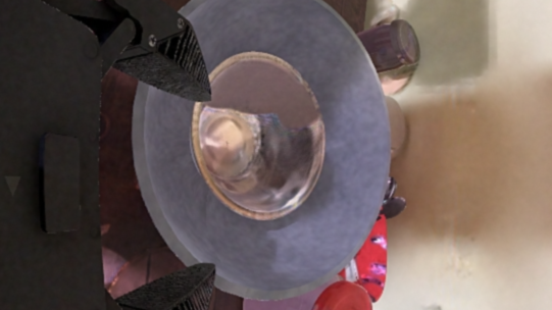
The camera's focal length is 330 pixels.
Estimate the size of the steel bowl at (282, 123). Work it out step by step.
True span ≈ 17.8 cm
Edge pixels: (257, 52), (257, 220)
Span in pixels = 220 - 52 = 168 px
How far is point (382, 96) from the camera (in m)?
0.417
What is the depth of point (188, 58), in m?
0.141
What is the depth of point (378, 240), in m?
0.475
